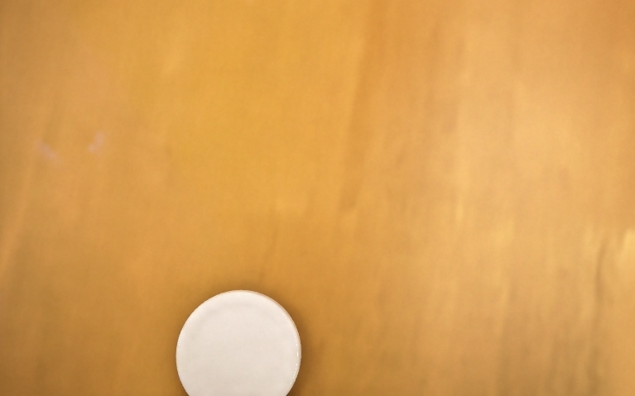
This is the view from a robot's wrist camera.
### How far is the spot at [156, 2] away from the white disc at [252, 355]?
around 9.4 centimeters

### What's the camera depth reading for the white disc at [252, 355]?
around 10.5 centimeters

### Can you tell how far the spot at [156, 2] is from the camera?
around 11.8 centimeters

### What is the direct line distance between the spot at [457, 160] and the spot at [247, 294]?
around 6.2 centimeters

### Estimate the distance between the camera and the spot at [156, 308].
around 11.0 centimeters

